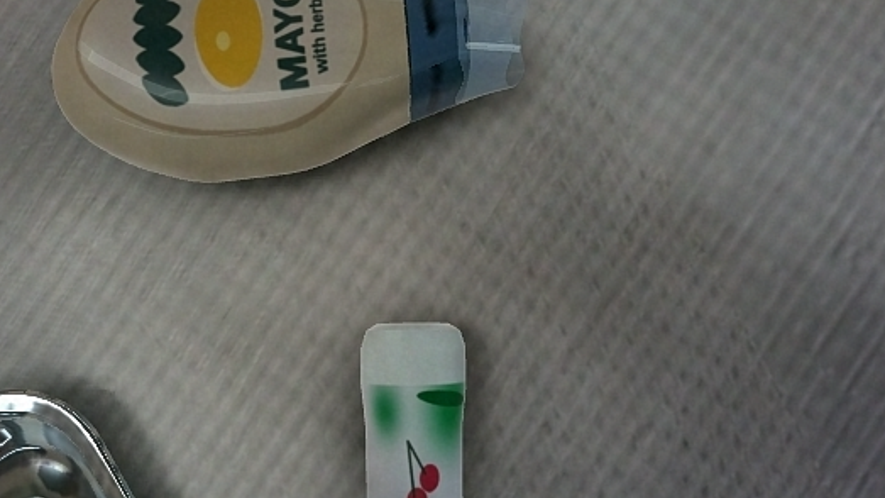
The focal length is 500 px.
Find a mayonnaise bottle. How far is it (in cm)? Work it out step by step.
Location: (188, 49)
Edge pixels: (52, 76), (522, 76)
Apparent size = 522 − 52 = 470 px
Actual size ≈ 14.8 cm
Distance from the camera = focal length × actual size ÷ apparent size = 500 × 14.8 ÷ 470 = 15.7 cm
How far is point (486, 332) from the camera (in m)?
0.193
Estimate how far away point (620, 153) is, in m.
0.198
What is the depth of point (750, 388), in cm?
19.2
